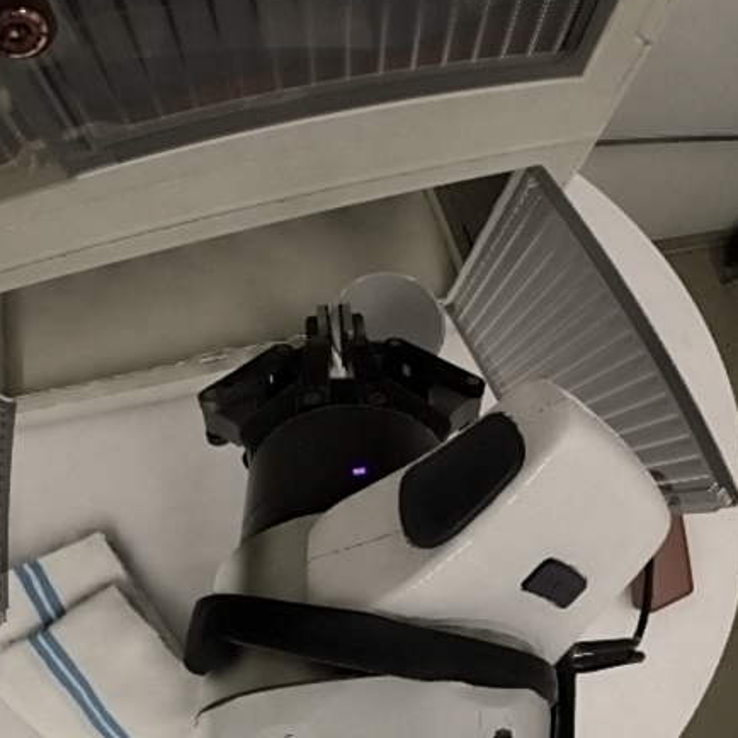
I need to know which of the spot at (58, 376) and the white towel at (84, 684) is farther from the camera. The spot at (58, 376)
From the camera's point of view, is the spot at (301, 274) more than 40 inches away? No
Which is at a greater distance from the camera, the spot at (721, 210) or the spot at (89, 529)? The spot at (721, 210)
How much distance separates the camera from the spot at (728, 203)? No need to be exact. Approx. 44 inches
